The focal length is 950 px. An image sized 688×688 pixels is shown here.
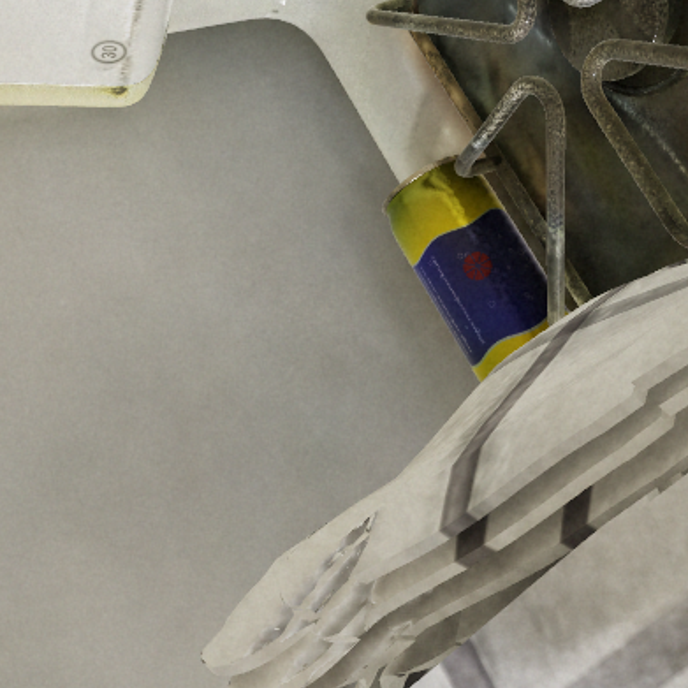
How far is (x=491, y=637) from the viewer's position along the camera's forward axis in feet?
0.31

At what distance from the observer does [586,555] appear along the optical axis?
8.8 centimetres

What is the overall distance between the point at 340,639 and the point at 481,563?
0.02 meters

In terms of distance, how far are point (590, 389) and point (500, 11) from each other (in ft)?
1.38

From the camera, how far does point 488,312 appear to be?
0.47m

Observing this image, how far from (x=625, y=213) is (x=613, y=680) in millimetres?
398

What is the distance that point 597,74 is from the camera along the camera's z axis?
37.7 centimetres

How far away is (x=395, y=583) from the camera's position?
0.11 m

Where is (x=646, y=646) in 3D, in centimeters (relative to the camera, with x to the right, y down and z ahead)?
(2.6, 2.6, 8.3)

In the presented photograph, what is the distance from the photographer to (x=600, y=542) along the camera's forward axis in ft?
0.29

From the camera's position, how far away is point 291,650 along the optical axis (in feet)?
0.36

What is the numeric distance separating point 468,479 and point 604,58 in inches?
11.91

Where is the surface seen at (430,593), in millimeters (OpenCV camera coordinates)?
(10, 29, 112)

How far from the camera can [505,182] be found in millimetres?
489

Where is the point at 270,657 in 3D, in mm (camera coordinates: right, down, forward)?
(-8, 35, 108)

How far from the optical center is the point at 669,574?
8.2cm
